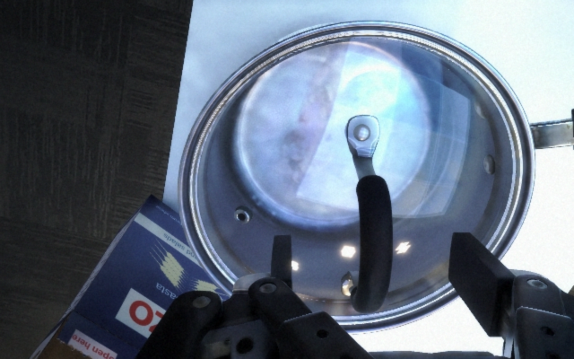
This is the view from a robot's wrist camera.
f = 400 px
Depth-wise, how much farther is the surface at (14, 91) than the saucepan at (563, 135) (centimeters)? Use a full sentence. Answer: Relative to the saucepan at (563, 135), the surface at (14, 91) is further back by 71.0 centimetres.
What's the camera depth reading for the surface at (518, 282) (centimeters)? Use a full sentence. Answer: The z-distance from the camera to the surface at (518, 282) is 11.6 centimetres.
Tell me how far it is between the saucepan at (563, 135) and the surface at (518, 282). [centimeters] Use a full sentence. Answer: Between the saucepan at (563, 135) and the surface at (518, 282), the distance is 11.4 centimetres.
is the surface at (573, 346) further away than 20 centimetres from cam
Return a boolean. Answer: false
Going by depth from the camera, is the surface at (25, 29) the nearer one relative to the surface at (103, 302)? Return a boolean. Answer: false
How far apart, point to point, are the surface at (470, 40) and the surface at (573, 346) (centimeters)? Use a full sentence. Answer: The straight-line distance between the surface at (470, 40) and the surface at (573, 346) is 22.7 centimetres.
